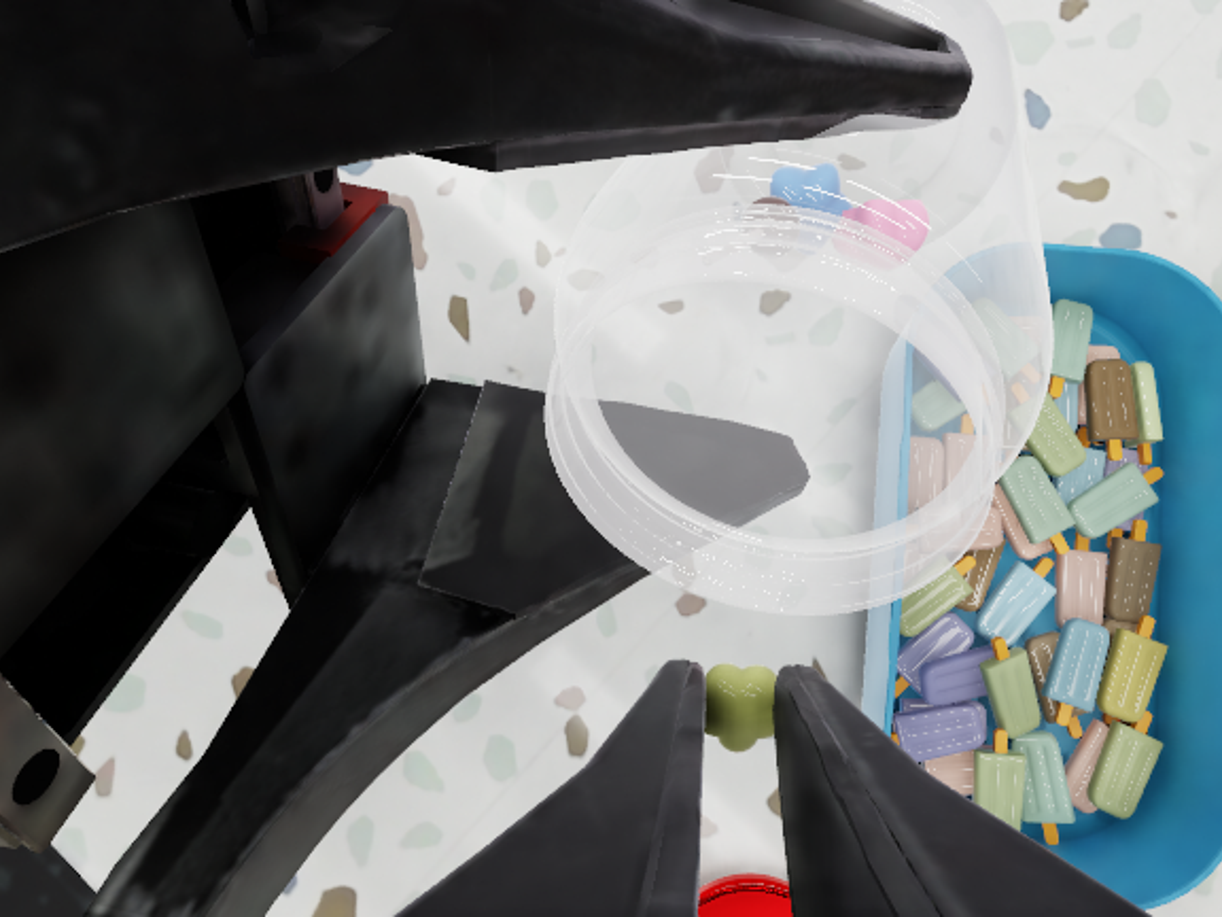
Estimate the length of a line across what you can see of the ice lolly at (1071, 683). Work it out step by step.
Actual span ≈ 3.4 cm
Opposite edges: (1060, 723), (1089, 622)
Span in the image = √((1089 - 1060)² + (723 - 622)²) = 105 px
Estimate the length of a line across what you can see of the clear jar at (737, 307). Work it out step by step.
Actual span ≈ 6.3 cm
Opposite edges: (555, 307), (1050, 307)
Span in the image = 1050 - 555 = 495 px
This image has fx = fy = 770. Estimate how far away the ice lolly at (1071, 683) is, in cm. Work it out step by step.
Distance from the camera = focal length × actual span / span in the image = 770 × 3.4 / 105 = 24.9 cm
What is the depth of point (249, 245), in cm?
11.9
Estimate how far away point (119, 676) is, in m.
0.101
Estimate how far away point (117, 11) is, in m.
0.042
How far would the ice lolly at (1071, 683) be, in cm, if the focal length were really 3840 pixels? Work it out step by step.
Distance from the camera = focal length × actual span / span in the image = 3840 × 3.4 / 105 = 124.3 cm
